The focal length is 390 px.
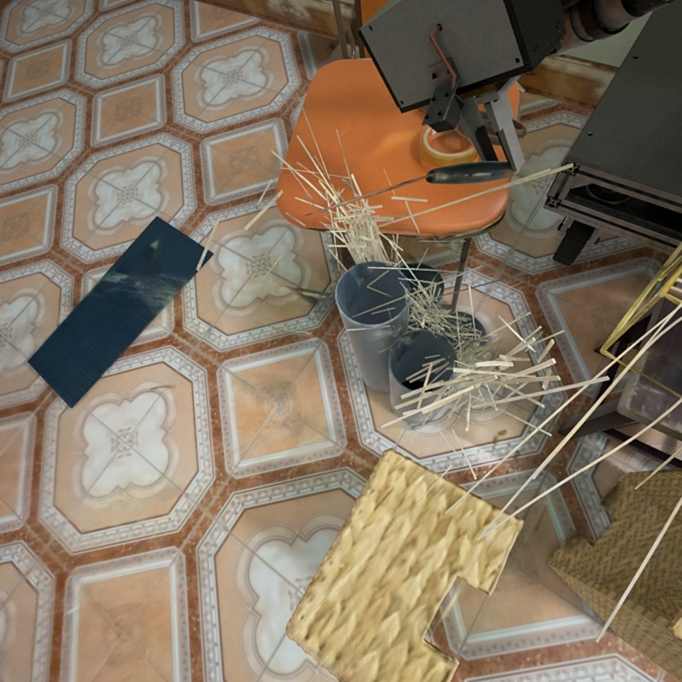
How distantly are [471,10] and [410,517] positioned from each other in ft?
1.66

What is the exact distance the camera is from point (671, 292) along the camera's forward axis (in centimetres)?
62.0

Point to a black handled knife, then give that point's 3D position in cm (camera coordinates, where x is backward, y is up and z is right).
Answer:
(472, 168), at (-36.0, 15.8, 12.1)

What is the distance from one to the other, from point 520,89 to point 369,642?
2.987ft

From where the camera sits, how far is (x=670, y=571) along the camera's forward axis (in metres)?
0.75

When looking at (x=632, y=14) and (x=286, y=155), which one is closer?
(x=632, y=14)

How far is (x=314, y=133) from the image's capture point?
2.266ft

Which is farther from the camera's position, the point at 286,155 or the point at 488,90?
the point at 286,155

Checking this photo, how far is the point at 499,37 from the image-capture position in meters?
0.28

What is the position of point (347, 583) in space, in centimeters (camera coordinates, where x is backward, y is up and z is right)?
(-48.2, -29.7, 0.8)

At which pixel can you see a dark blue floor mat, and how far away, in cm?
(78, 366), 113.2 cm

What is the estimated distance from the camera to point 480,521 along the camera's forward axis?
0.48 m

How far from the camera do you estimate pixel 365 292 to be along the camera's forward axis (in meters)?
0.67

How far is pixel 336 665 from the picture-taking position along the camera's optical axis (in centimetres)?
45.4

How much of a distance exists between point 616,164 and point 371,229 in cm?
46.6

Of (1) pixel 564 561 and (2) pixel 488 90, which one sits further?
(1) pixel 564 561

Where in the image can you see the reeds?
(470,359)

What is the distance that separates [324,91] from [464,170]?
497 mm

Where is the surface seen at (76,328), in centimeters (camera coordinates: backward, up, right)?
(-118.1, 3.9, -79.5)

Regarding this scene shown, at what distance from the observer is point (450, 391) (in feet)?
1.48
